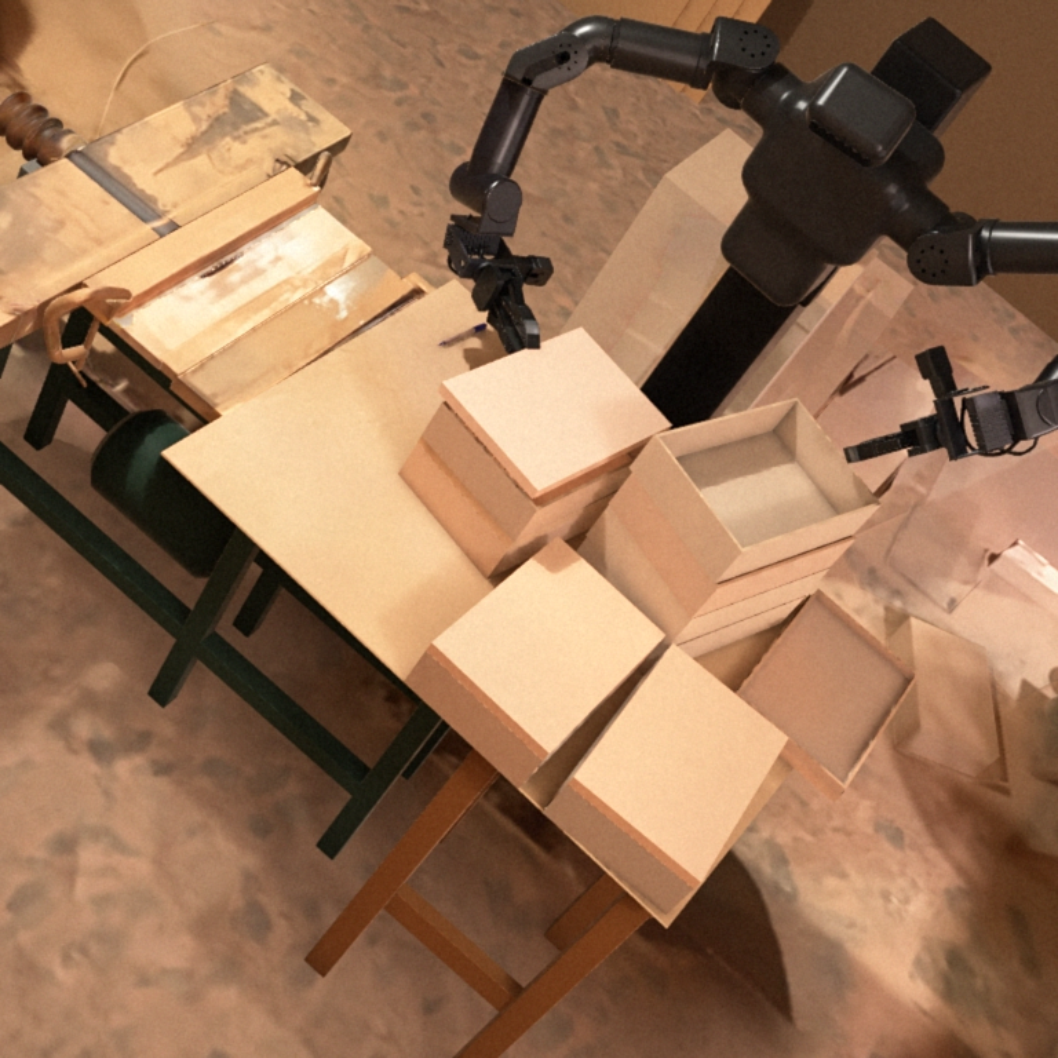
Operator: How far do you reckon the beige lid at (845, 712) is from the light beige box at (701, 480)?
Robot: 0.49 m
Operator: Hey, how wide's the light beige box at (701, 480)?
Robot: 0.26 m
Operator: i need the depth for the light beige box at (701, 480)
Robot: 2.78 m
